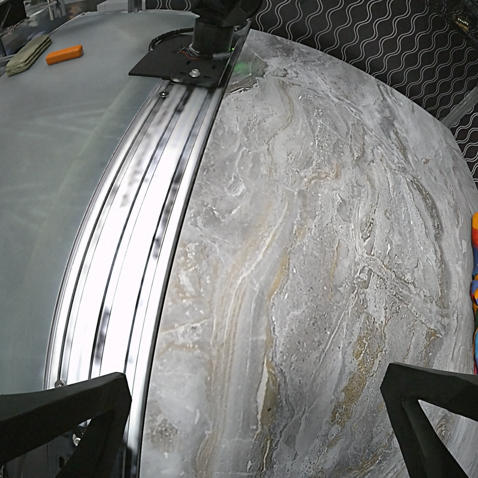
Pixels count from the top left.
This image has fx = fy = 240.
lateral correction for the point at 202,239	Left.
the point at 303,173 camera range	266 millimeters.
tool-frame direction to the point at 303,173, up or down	Up.
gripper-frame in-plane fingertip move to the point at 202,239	Left: 40 millimeters; up: 40 millimeters.
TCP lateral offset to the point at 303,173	Right: 67 millimeters.
